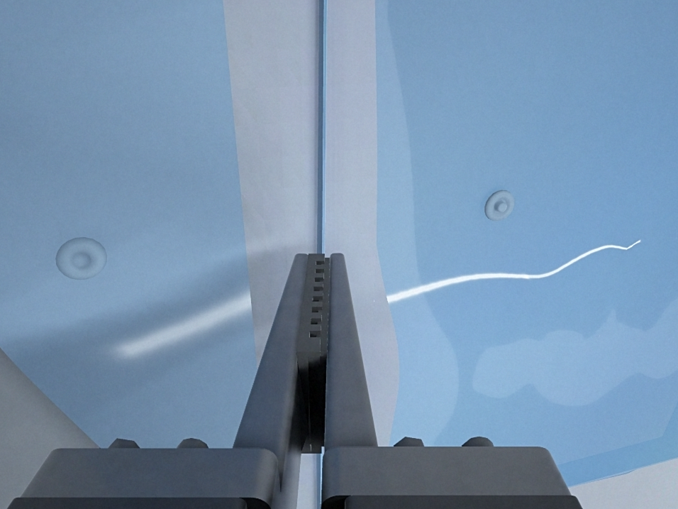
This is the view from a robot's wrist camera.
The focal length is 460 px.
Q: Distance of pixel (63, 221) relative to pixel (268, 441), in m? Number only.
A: 0.080
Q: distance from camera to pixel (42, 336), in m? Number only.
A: 0.115
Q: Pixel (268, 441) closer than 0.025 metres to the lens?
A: No
